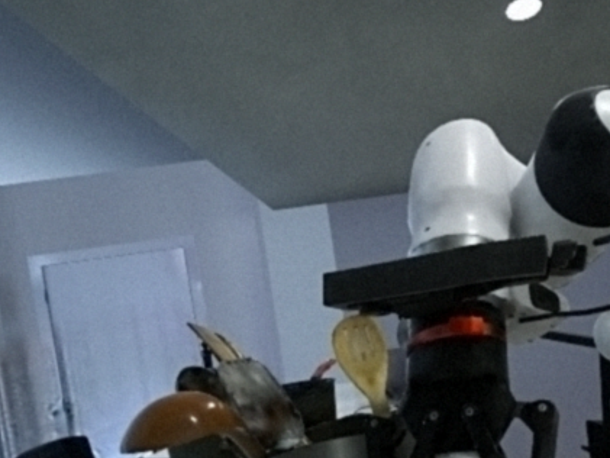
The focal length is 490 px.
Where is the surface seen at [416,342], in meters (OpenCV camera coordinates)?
(0.078, 0.080, 0.329)

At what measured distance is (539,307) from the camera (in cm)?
33.7

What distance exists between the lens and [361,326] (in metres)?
0.598

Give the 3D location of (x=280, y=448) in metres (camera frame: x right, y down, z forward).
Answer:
(-0.021, 0.202, 0.440)

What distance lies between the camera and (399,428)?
0.329 metres

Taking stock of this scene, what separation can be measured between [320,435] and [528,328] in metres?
0.278

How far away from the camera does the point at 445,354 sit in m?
0.306

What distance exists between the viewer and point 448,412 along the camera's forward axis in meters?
0.307

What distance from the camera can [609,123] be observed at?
0.975ft

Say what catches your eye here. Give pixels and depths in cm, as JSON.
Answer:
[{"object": "serving spoon", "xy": [260, 386], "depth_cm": 44.6}, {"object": "brown ladle", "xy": [197, 407], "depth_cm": 39.0}, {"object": "slotted wooden spoon", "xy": [377, 367], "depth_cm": 55.8}]

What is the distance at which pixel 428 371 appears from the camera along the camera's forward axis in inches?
12.21

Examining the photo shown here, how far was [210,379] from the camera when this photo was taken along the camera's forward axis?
1.810 ft

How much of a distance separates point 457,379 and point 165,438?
0.697 ft
